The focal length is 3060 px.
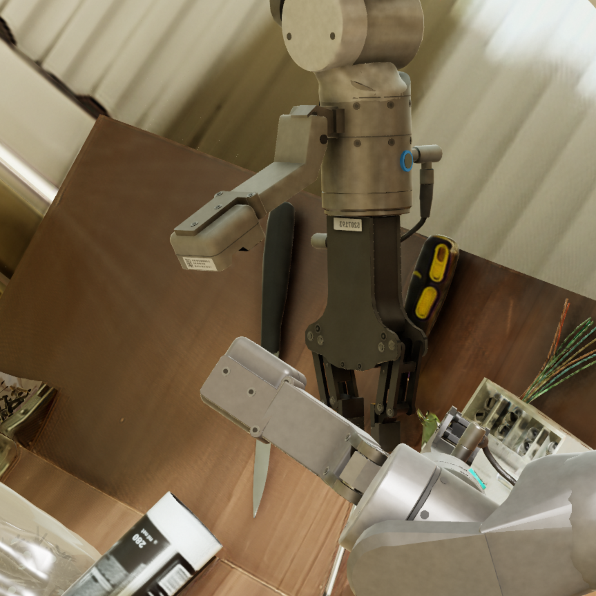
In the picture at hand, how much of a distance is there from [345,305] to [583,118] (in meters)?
0.874

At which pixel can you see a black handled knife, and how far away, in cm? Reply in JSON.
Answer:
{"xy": [275, 280], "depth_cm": 207.0}

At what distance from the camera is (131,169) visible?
2.262 meters

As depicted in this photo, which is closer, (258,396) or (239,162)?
(258,396)

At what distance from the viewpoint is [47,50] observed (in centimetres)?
239.6

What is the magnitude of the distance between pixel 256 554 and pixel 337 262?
20.6 centimetres

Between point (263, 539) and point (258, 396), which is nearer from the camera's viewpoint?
point (258, 396)

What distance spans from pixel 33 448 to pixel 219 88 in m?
0.429

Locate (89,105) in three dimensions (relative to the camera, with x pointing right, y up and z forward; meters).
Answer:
(-0.166, 0.153, 2.432)

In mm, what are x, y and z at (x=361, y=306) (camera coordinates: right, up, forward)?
(40, -6, 1909)

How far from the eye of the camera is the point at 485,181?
269.9cm

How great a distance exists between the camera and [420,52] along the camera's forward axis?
2.618 metres

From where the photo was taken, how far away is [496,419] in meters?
1.823

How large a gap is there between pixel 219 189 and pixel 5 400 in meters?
0.228

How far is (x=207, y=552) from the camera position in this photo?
6.466 ft

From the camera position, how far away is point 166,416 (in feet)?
6.931

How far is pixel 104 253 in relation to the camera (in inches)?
88.25

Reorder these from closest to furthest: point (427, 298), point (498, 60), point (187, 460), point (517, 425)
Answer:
1. point (517, 425)
2. point (427, 298)
3. point (187, 460)
4. point (498, 60)
